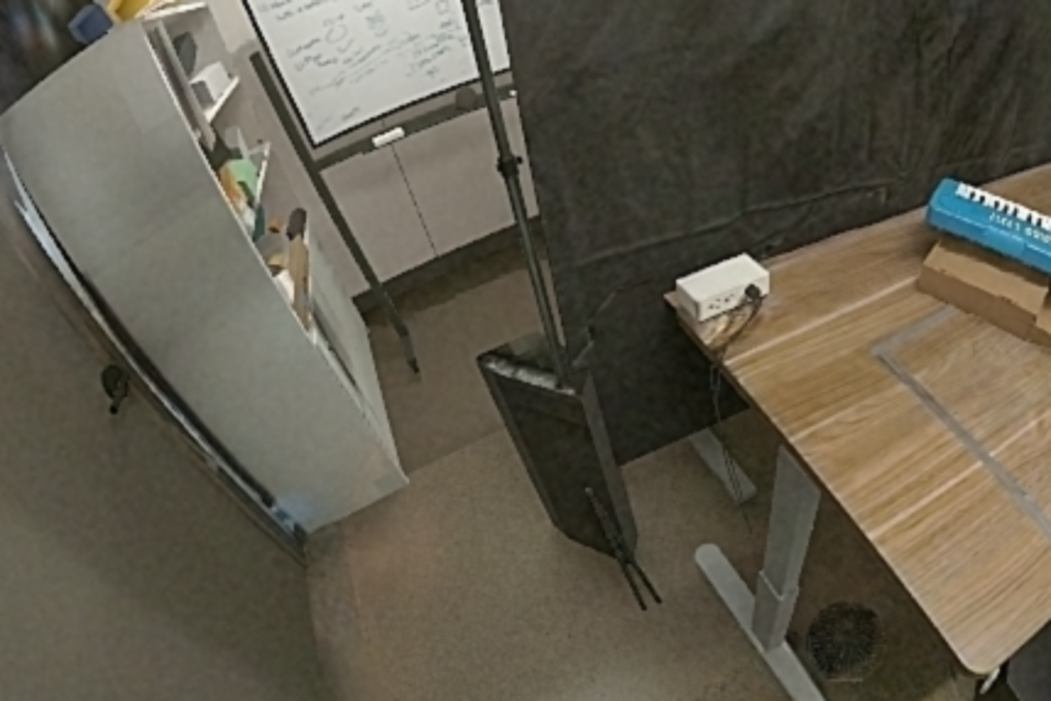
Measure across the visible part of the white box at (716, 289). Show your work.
True span ≈ 14.9 cm
Opposite edges: (683, 303), (766, 270)
Apparent span = sqrt((766 - 683)^2 + (303 - 270)^2) = 89 px
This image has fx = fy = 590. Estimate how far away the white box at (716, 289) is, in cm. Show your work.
Distance = focal length * true span / apparent span = 590 * 14.9 / 89 = 98.8 cm
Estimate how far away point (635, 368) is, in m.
1.201
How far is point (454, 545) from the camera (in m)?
1.773
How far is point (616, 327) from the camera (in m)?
1.104
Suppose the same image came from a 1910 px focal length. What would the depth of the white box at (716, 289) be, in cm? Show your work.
Distance = focal length * true span / apparent span = 1910 * 14.9 / 89 = 319.8 cm
